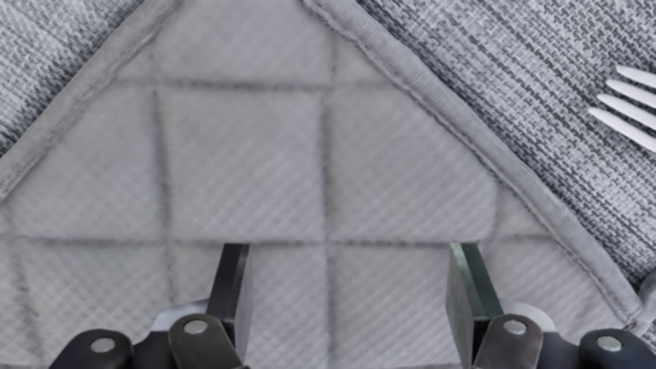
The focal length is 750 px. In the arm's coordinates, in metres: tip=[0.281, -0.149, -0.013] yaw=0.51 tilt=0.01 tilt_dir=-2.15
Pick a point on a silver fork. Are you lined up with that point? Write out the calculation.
Silver fork: at (635, 131)
Where the gripper would land: (347, 216)
Error right in the picture ~ 0.091 m
Error up in the picture ~ 0.026 m
Picture right, in the arm's axes = (cos(yaw), sin(yaw)) = (cos(0.51), sin(0.51)) = (0.873, 0.488)
Picture up, in the arm's axes = (-sin(yaw), cos(yaw)) = (-0.488, 0.873)
Move = error right * picture right + error up * picture up = 0.091 * (0.873, 0.488) + 0.026 * (-0.488, 0.873) = (0.067, 0.067) m
Goal = tip + move = (0.281, -0.149) + (0.067, 0.067) = (0.348, -0.082) m
Length of the move = sqrt(0.067**2 + 0.067**2) = 0.095 m
Lined up (within 0.02 m)? 0.095 >= 0.02, so no
